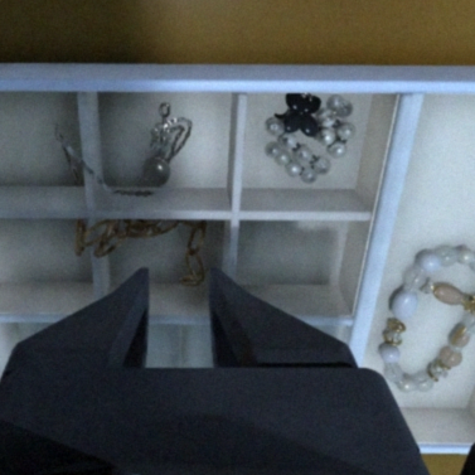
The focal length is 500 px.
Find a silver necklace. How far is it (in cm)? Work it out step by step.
Position in the image: (150, 173)
Edges: (149, 184), (175, 118)
Size in the image = sqrt((175 - 149)^2 + (184 - 118)^2) = 71 px
Actual size: about 2.4 cm
Depth = focal length * actual size / size in the image = 500 * 2.4 / 71 = 16.9 cm
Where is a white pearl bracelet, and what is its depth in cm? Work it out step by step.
Position in the image: (334, 108)
Edges: (284, 171), (335, 94)
Size in the image = sqrt((335 - 284)^2 + (171 - 94)^2) = 92 px
Actual size: about 3.0 cm
Depth = focal length * actual size / size in the image = 500 * 3.0 / 92 = 16.3 cm
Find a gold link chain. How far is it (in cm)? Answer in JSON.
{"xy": [81, 242], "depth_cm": 16.0}
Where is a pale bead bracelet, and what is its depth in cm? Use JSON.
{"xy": [415, 279], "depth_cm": 18.6}
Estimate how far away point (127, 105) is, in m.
0.165
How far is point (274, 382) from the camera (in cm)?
8.8
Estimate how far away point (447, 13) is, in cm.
15.4
